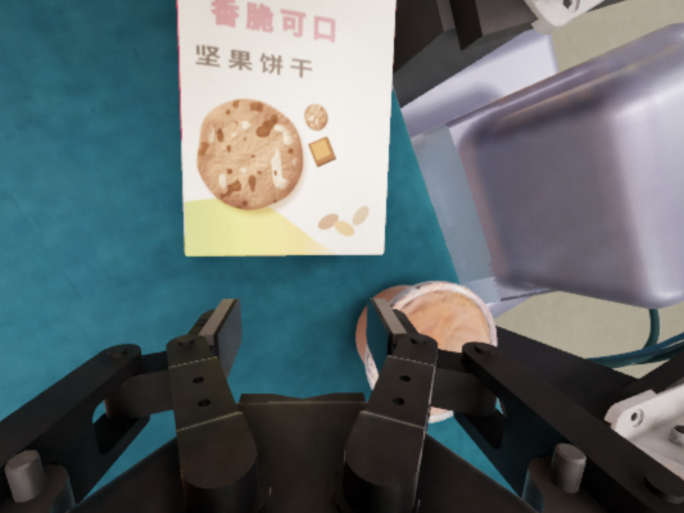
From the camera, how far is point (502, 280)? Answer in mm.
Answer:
Around 470 mm.
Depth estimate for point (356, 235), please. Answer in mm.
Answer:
Around 183 mm.
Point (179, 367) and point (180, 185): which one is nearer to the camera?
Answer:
Point (179, 367).
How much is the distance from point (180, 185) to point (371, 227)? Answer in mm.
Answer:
Around 113 mm.
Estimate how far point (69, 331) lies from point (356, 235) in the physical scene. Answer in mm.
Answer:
Around 169 mm.
